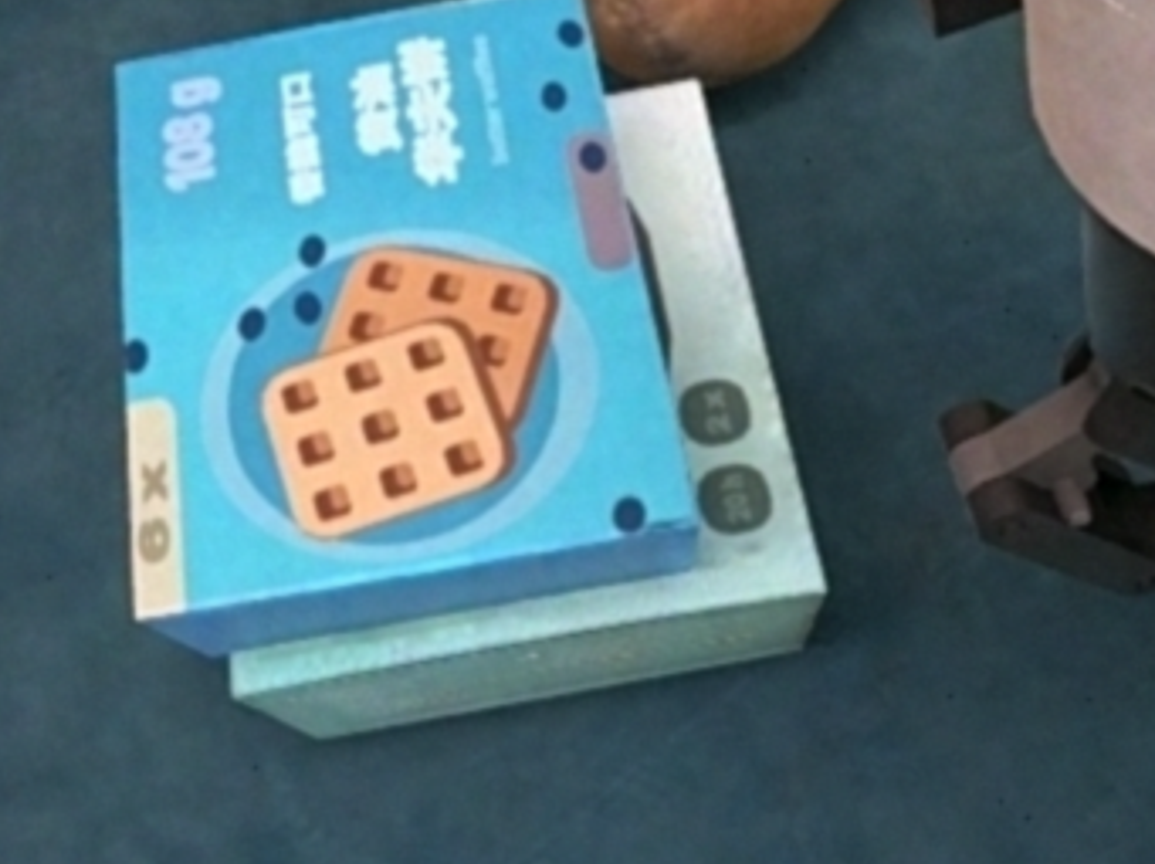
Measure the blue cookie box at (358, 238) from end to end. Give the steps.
Physical size ≈ 16.5 cm
Edges: (319, 23), (427, 616)
Size in the image = √((427 - 319)² + (616 - 23)²) = 603 px
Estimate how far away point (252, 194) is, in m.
0.36
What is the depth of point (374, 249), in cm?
34.6
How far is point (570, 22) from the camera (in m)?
0.37
